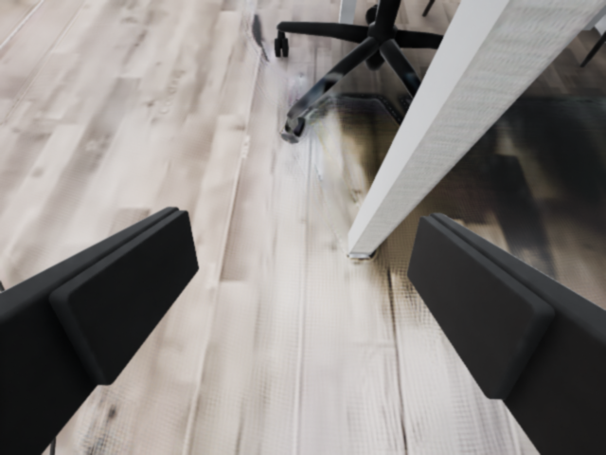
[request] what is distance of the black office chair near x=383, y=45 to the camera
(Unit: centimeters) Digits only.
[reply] 64
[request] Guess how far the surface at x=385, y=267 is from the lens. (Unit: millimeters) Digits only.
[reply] 552
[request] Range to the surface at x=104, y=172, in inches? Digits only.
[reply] 26
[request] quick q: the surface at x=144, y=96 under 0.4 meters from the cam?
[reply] no
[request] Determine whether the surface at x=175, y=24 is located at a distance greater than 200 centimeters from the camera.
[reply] no
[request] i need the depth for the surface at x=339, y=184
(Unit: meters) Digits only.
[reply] 0.64
